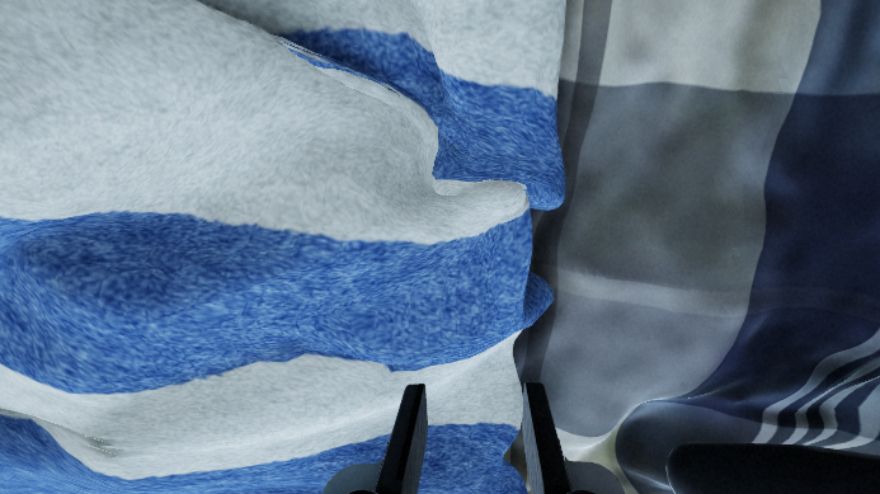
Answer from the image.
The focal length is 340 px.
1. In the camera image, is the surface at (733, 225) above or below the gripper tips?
above
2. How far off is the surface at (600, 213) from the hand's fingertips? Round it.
8 cm
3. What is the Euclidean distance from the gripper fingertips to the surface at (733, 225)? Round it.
11 cm
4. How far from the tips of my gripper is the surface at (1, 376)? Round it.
17 cm
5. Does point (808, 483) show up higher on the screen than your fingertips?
no
